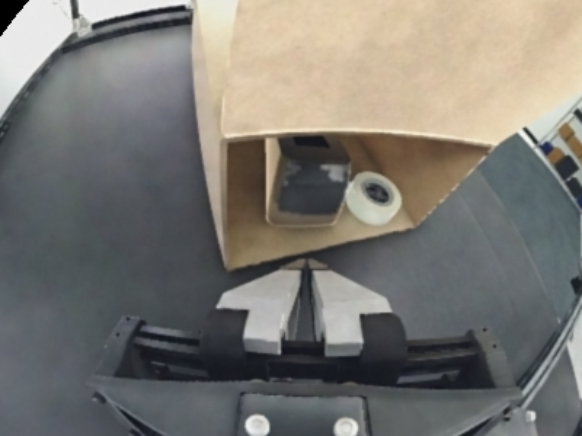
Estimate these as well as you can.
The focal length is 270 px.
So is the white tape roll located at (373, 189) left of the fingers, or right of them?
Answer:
right
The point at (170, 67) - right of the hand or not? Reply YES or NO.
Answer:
NO
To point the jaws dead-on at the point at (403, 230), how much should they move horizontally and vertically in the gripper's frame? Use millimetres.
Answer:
92 to the right, 17 down
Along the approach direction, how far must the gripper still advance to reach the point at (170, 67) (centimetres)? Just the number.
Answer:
26.1
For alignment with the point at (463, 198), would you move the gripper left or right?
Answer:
right
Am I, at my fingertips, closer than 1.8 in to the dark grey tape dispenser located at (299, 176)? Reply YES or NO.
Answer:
NO
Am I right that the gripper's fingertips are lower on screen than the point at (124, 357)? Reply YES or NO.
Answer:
NO
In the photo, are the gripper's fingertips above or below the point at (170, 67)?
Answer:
below
